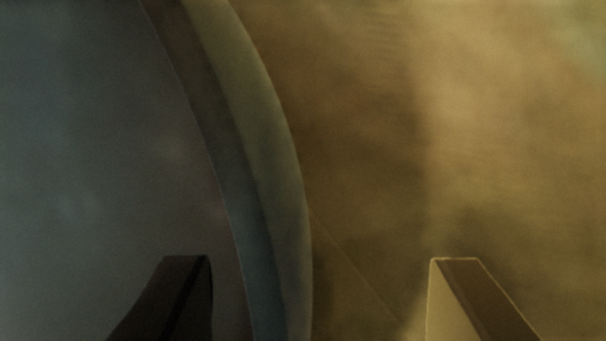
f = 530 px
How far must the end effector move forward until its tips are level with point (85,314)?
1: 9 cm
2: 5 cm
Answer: 2
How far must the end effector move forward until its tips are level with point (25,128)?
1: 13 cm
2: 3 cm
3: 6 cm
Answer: 3
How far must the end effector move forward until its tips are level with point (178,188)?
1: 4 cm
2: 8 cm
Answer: 1
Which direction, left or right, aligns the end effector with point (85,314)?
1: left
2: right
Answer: 1
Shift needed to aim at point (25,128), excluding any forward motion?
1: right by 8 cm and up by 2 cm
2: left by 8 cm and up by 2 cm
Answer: 2
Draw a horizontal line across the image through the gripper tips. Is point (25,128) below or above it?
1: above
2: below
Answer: 1
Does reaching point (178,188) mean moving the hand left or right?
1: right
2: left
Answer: 2
